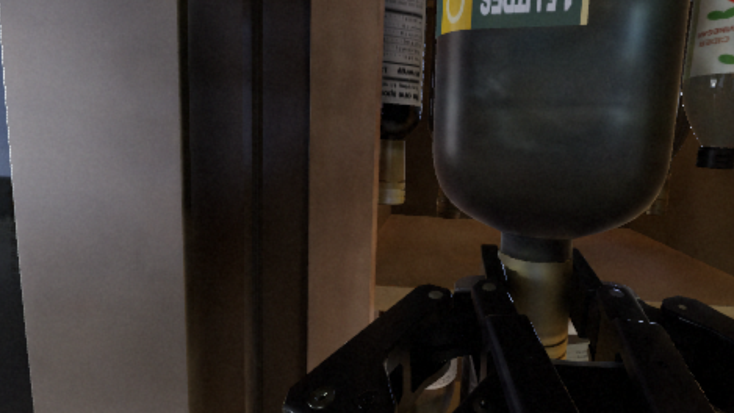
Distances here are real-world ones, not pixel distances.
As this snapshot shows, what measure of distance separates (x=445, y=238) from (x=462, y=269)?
102 mm

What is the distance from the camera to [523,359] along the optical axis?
80mm

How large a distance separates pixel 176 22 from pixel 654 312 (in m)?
0.19

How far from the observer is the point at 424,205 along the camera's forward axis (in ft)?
1.71

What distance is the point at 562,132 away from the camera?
95mm

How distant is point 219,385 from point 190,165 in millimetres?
101

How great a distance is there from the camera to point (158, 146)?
5.95 inches

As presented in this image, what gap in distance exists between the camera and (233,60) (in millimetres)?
172

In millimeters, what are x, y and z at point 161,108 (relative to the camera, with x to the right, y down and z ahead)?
(-68, -36, 148)

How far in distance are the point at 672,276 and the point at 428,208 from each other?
0.31m

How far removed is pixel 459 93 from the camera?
108 millimetres

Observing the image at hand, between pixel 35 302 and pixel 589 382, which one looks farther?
pixel 35 302

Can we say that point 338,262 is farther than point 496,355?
Yes

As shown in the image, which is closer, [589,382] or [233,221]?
[589,382]

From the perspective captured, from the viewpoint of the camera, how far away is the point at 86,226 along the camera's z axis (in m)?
0.16

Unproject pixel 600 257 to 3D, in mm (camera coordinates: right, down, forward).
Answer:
(245, 52, 334)

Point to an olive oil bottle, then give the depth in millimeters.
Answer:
(584, 3), 87 millimeters

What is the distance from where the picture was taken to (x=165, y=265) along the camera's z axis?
0.16 metres
